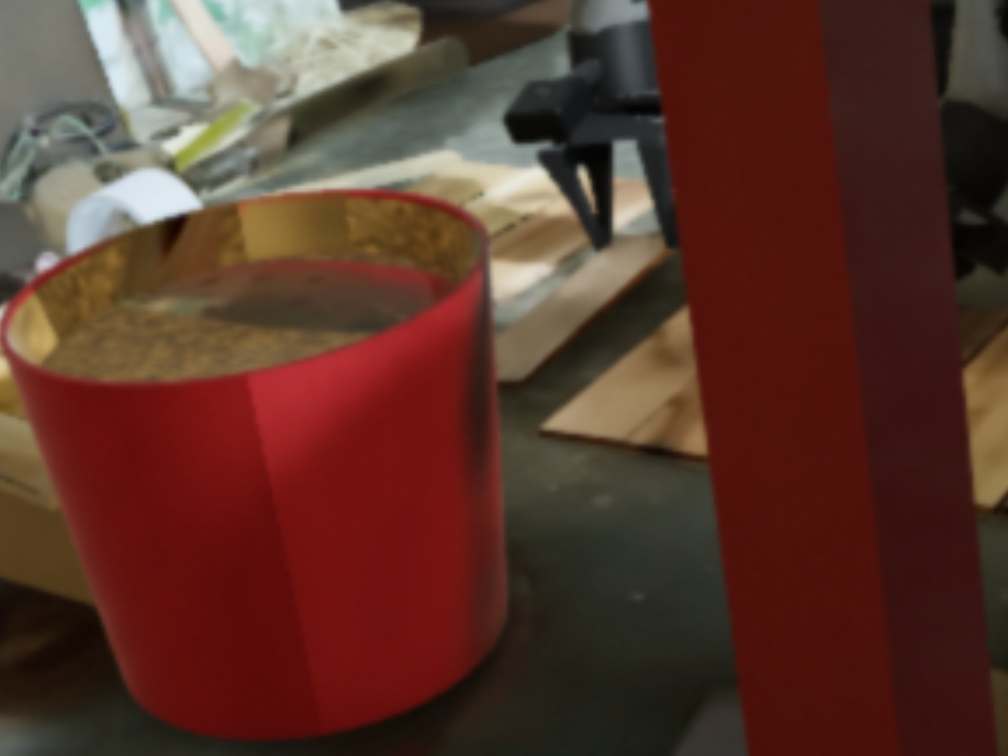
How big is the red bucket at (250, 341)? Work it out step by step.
Actual size ~ 20.3 cm
Edge pixels: (53, 483), (500, 448)
Apparent size = sqrt((500 - 53)**2 + (483 - 448)**2) = 448 px
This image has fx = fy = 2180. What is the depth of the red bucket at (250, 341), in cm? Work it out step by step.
Distance = focal length * actual size / apparent size = 2180 * 20.3 / 448 = 98.8 cm
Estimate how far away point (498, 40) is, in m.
2.014
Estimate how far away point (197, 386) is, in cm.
90.7
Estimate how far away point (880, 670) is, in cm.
49.5
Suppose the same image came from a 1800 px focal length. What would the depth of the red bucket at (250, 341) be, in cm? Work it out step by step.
Distance = focal length * actual size / apparent size = 1800 * 20.3 / 448 = 81.6 cm
